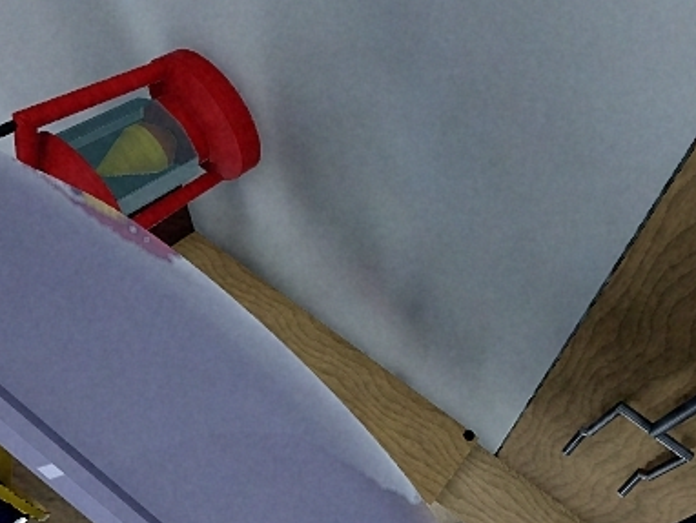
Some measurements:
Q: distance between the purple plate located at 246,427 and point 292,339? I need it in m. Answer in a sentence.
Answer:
Point 292,339 lies at a distance from the purple plate located at 246,427 of about 0.291 metres.
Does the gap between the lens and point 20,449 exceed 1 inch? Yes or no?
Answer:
Yes.
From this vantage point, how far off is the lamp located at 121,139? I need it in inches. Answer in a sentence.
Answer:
Along the camera's viewing axis, the lamp located at 121,139 is 10.0 inches out.
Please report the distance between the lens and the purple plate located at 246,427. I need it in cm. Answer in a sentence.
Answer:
The range from the camera to the purple plate located at 246,427 is 5.8 centimetres.
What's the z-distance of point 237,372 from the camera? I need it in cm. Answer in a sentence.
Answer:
In this image, the depth of point 237,372 is roughly 6.3 centimetres.
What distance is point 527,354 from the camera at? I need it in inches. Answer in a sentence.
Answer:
From the viewpoint of this photo, point 527,354 is 9.2 inches away.
